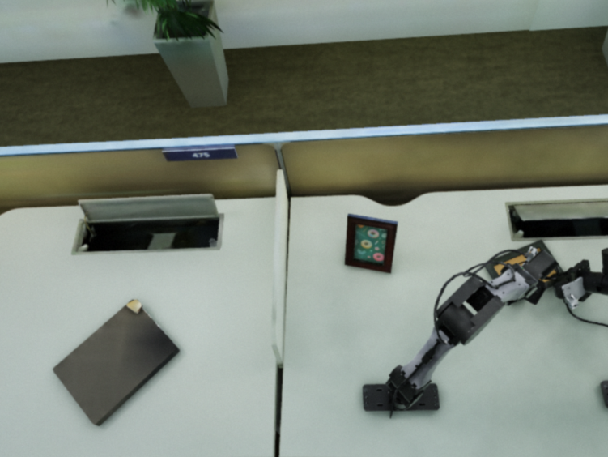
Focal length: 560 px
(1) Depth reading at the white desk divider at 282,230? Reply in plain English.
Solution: About 1.65m.
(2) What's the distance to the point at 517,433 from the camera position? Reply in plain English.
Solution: Roughly 1.45m.
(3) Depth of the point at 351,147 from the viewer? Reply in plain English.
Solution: About 1.66m from the camera.
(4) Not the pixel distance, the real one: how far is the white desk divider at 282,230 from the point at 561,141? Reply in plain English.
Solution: Straight line: 0.85m.
